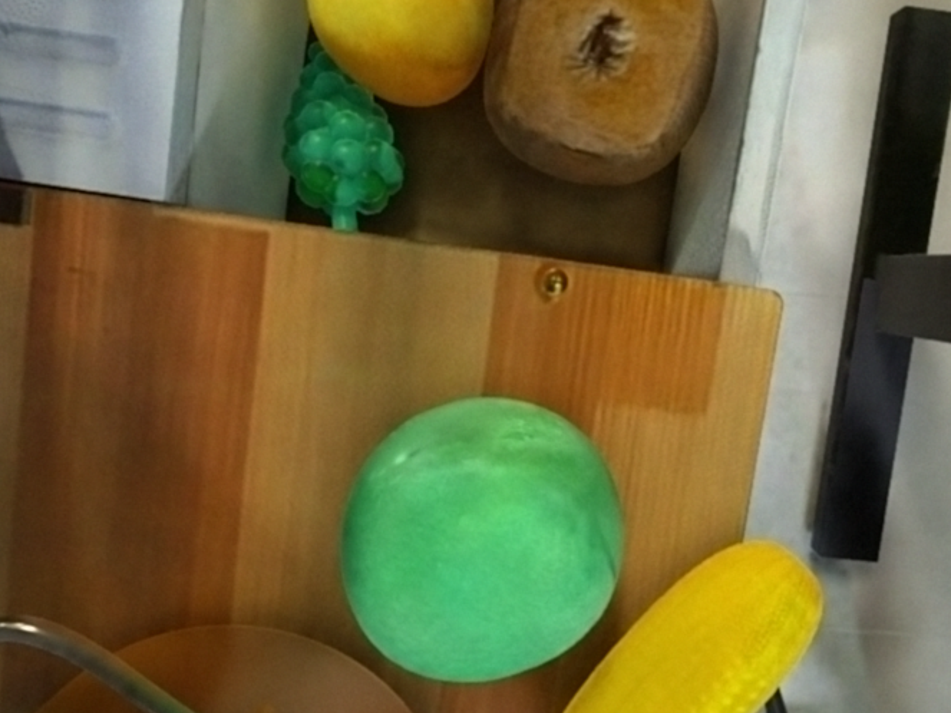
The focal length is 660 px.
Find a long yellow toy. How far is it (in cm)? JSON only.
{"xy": [710, 693], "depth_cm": 15.1}
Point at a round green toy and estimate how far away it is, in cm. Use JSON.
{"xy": [532, 541], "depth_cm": 11.8}
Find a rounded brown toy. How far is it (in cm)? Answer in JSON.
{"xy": [636, 62], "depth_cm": 19.5}
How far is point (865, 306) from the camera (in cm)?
72.1
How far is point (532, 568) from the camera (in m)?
0.12
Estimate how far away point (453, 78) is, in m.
0.22
